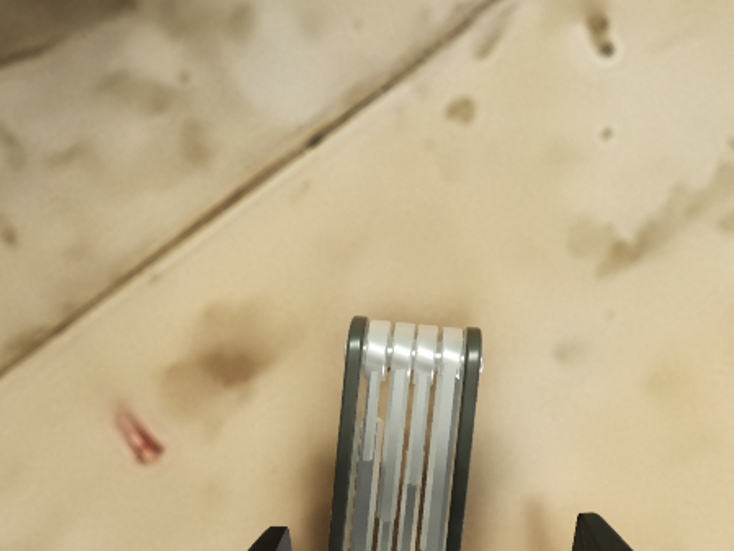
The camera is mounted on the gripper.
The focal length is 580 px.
The axial distance from the jaws to point (x=416, y=519) is 2.7cm.
Getting the TCP in line with point (x=412, y=429) takes 0.4cm left and 0.0cm up.
I need to move sideways to line up with point (x=416, y=519), and the move is 0.3cm left.
